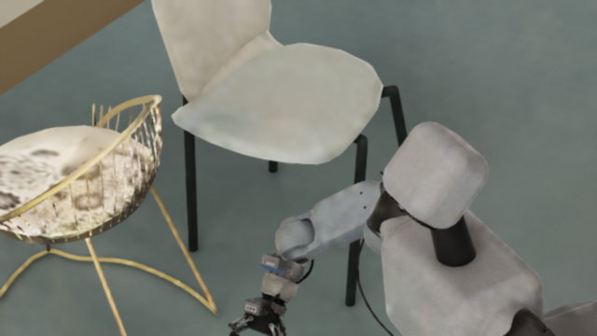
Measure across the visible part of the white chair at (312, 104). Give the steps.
Physical size ~ 52.7 cm
Endpoints: (177, 125), (399, 92)
Apparent size = sqrt((399 - 177)**2 + (125 - 92)**2) = 224 px
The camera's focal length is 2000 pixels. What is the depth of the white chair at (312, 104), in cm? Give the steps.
Depth = focal length * physical size / apparent size = 2000 * 52.7 / 224 = 470.5 cm
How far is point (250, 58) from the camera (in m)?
4.82
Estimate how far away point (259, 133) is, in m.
4.56
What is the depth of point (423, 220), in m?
3.47
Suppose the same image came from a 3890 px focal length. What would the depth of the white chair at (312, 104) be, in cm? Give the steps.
Depth = focal length * physical size / apparent size = 3890 * 52.7 / 224 = 915.2 cm
